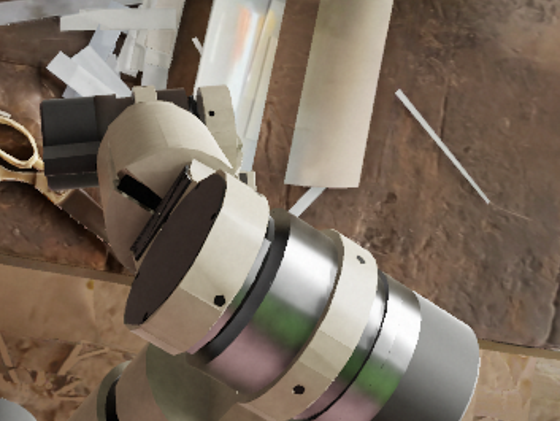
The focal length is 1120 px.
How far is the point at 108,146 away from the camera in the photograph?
0.592 m

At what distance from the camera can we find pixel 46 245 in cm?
103.7

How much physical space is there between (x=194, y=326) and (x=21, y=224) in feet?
2.087

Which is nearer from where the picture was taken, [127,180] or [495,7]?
[127,180]

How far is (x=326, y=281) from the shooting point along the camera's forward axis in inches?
17.86

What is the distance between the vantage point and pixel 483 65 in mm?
1156

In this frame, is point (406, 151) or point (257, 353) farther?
point (406, 151)

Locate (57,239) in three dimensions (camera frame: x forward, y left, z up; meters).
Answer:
(1.040, 0.208, -0.027)

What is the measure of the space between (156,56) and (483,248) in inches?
14.57

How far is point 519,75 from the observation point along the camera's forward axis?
1.157 m

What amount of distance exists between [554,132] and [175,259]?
2.505 feet

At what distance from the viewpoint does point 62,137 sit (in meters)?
0.669

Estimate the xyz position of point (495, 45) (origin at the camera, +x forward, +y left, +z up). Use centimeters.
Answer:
(116.5, -22.1, 16.9)

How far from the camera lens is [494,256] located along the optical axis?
1.091 meters

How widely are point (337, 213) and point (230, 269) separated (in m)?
0.653

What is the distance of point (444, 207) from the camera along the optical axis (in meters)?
1.101

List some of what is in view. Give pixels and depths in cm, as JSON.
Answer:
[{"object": "curled sheet", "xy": [338, 100], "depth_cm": 111.2}, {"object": "scissors", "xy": [65, 200], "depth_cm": 104.3}, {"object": "steel ruler", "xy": [26, 7], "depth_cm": 110.9}, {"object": "pale flat strip", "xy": [95, 65], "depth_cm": 109.6}]
